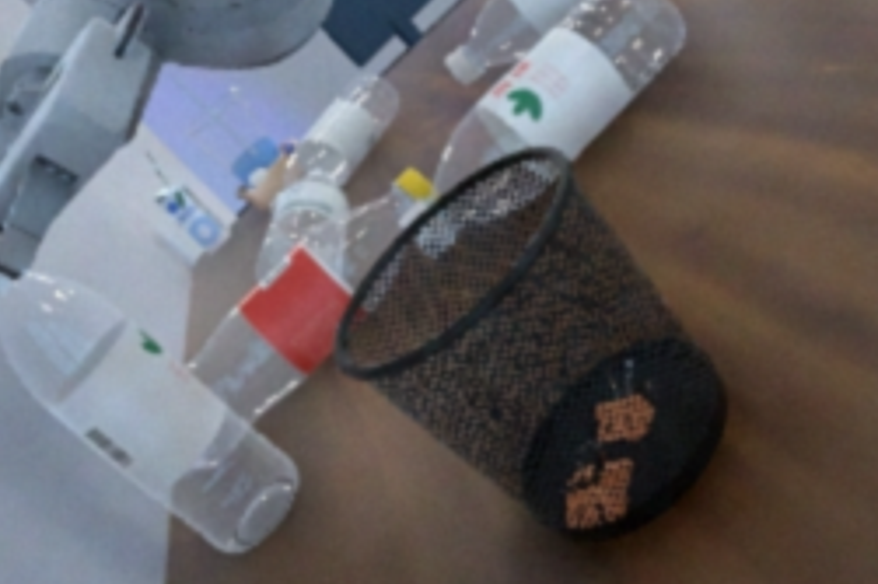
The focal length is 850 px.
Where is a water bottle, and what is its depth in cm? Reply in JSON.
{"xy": [589, 75], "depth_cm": 47.0}
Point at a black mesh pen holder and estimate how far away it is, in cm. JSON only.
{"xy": [697, 449], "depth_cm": 23.8}
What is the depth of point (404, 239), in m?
0.292
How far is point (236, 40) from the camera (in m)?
0.469
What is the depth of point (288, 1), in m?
0.462
